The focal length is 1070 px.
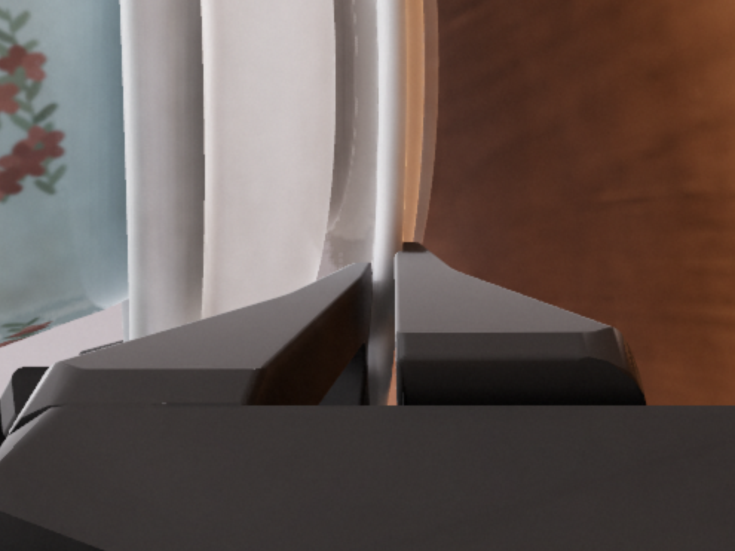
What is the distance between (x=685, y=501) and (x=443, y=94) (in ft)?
0.775

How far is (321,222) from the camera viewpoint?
209 millimetres

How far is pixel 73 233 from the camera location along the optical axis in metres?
0.209

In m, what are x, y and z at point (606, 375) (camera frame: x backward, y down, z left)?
(-0.084, 0.008, -0.019)

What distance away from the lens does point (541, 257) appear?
10.22 inches

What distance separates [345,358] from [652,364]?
10.5 cm

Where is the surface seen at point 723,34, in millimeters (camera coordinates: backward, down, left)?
(-172, -40, -59)

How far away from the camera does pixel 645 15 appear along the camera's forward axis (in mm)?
193

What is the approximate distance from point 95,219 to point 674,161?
0.111m

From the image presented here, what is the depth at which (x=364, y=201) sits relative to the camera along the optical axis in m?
0.216

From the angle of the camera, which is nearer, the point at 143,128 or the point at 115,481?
the point at 115,481

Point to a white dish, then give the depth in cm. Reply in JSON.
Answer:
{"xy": [259, 8], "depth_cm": 18.2}

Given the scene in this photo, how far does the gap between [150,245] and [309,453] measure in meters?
0.116

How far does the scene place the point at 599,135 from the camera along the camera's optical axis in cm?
21.9

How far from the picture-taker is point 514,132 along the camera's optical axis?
0.260 m

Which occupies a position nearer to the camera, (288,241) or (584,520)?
(584,520)

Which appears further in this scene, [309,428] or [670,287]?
[670,287]

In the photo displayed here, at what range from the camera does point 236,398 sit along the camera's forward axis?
86mm
